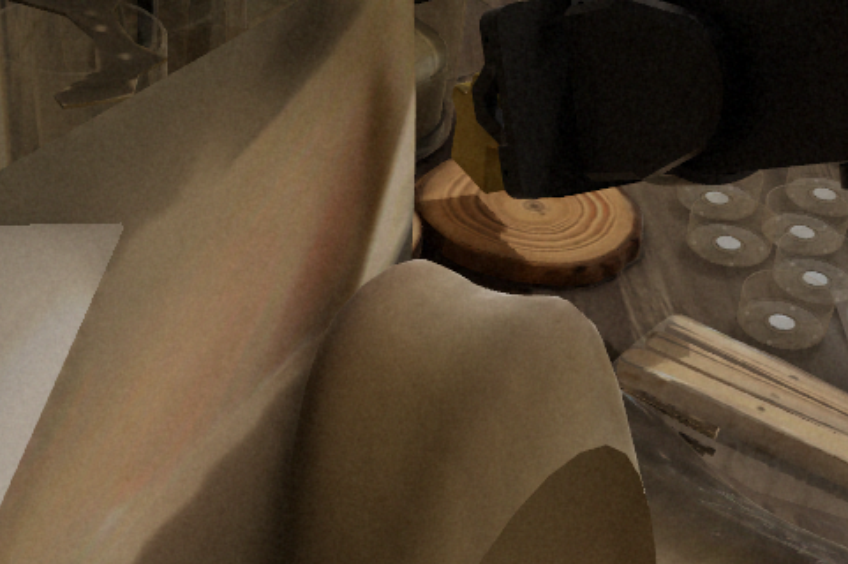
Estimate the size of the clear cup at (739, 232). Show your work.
True span ≈ 3.6 cm
Opposite edges: (689, 219), (773, 241)
Apparent span = √((773 - 689)² + (241 - 219)²) = 87 px
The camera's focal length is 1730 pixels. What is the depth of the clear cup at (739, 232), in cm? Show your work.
Distance = focal length × true span / apparent span = 1730 × 3.6 / 87 = 71.6 cm
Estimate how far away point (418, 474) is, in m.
0.395
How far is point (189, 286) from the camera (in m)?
0.360
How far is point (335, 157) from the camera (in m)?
0.401
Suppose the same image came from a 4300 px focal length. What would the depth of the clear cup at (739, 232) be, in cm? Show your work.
Distance = focal length × true span / apparent span = 4300 × 3.6 / 87 = 177.9 cm
